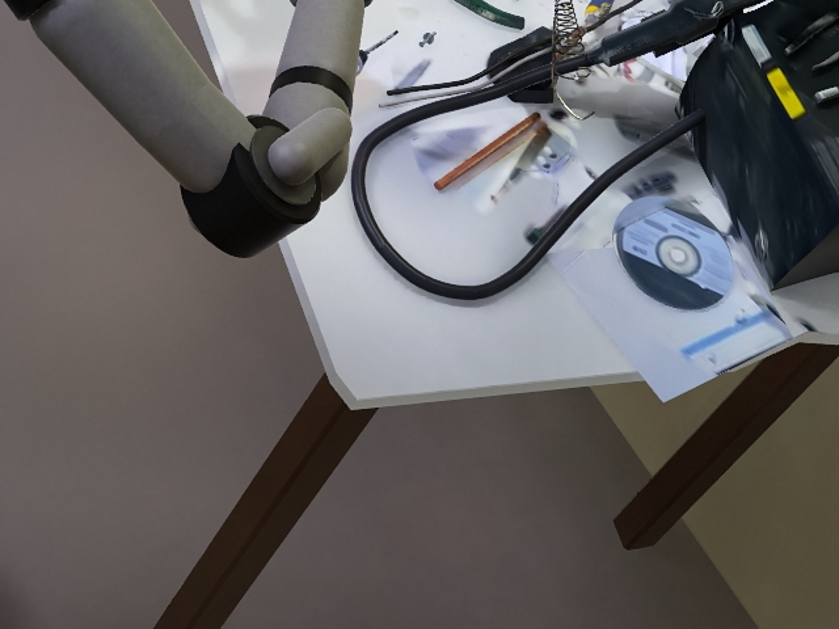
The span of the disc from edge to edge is 0.12 m.
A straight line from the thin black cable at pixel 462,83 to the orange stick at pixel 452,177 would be 0.11 m long.
